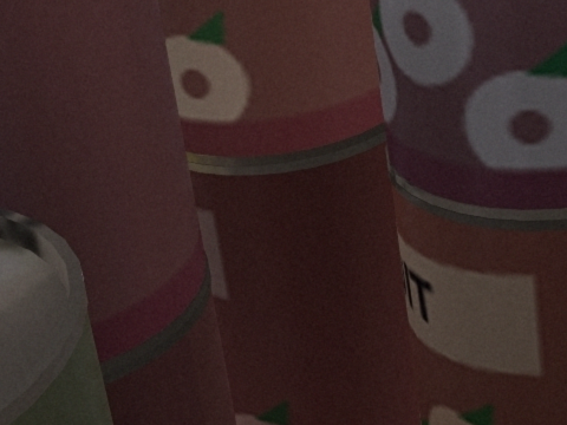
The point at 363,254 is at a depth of 31.5 centimeters.
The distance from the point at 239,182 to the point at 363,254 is 3.4 centimeters.
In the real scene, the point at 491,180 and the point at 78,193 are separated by 7.9 centimeters, point to point.
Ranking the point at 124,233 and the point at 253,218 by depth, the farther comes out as the point at 253,218.
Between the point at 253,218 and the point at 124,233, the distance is 7.0 centimeters.
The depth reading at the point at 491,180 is 26.2 centimeters.
